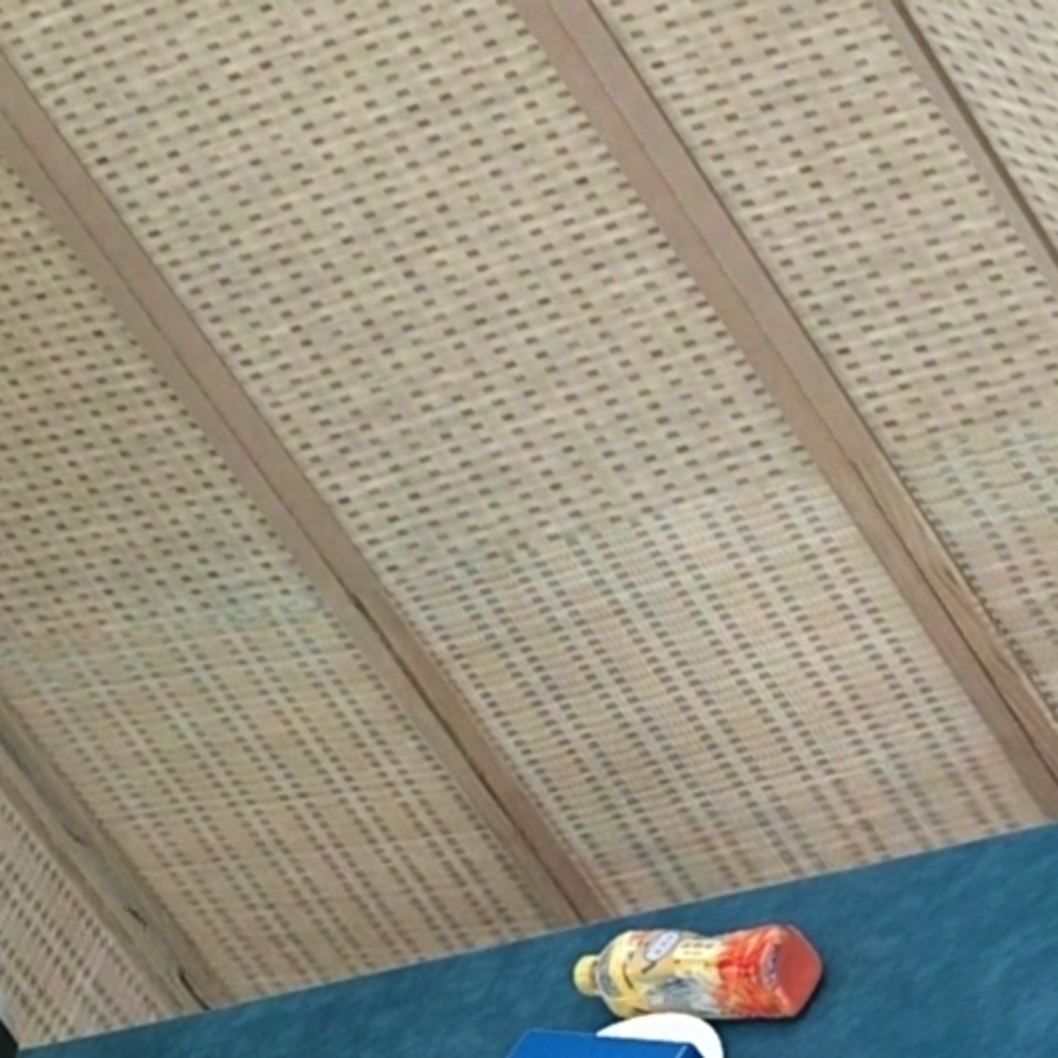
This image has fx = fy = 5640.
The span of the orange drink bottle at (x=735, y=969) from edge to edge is 0.06 m.
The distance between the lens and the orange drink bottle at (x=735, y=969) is 4.24 m.
